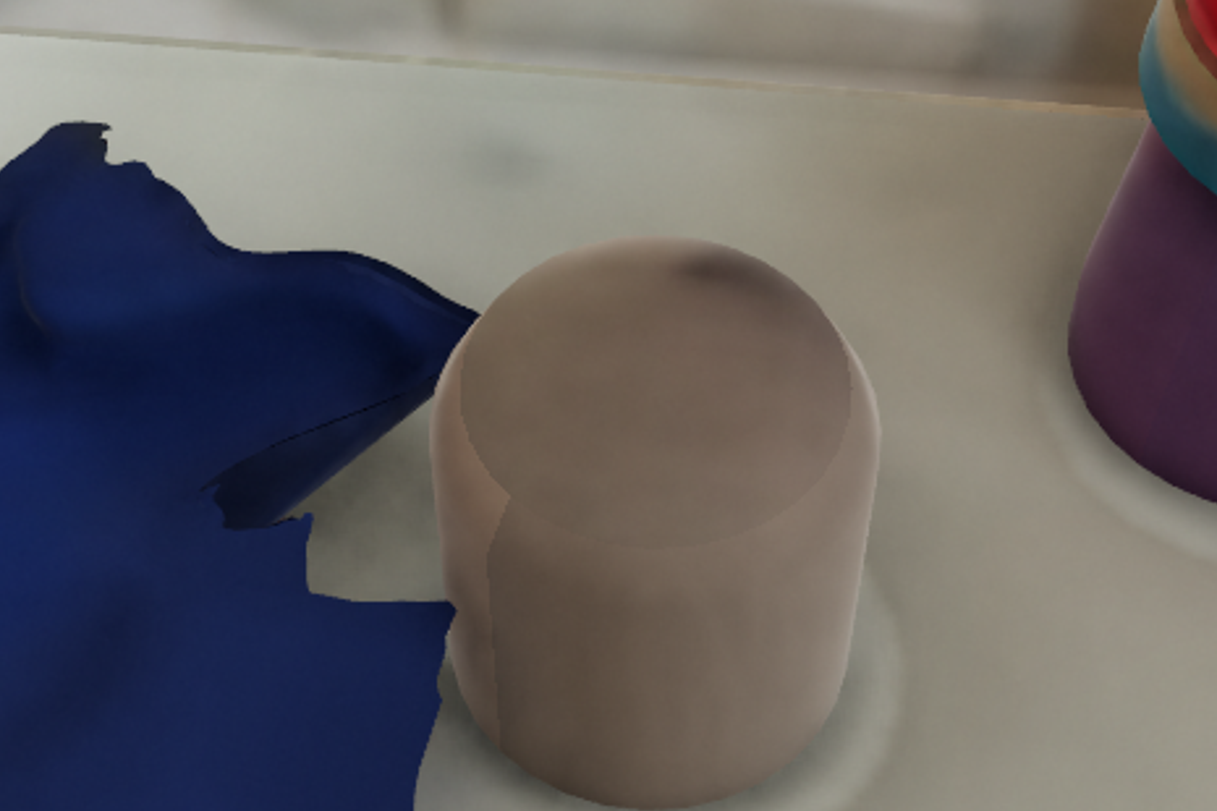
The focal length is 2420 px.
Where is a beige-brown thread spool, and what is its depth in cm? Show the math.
Location: (603, 665)
Opposite edges: (655, 235), (655, 810)
Size in pixels = 810 - 235 = 575 px
Real size ≈ 9.0 cm
Depth = focal length * real size / size in pixels = 2420 * 9.0 / 575 = 37.9 cm
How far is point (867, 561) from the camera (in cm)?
41.0
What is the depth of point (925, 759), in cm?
38.8
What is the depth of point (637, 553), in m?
0.330
